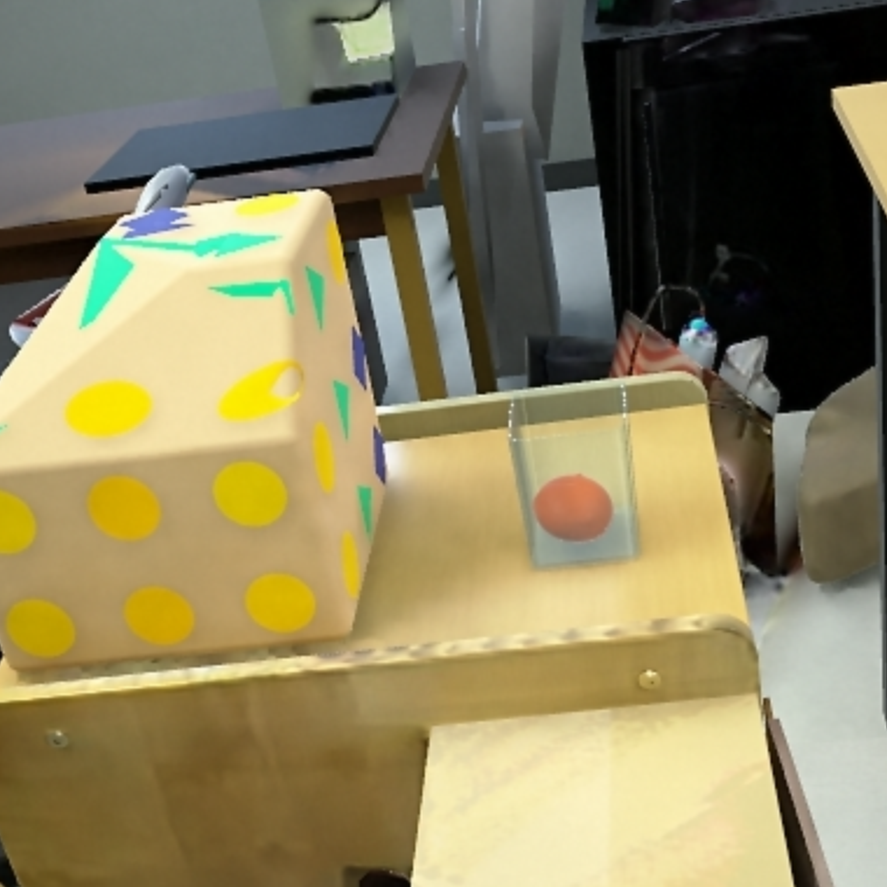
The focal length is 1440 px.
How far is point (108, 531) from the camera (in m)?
0.68
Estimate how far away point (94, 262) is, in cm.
73.2
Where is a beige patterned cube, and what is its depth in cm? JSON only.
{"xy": [157, 447], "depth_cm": 66.2}
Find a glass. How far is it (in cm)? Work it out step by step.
Position in the image: (577, 517)
Endpoints: (564, 385), (582, 566)
Size in the image = √((582 - 564)² + (566 - 385)²) = 182 px
Physical size ≈ 9.6 cm
Depth = focal length · physical size / size in the image = 1440 · 9.6 / 182 = 76.0 cm
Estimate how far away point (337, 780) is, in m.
0.70
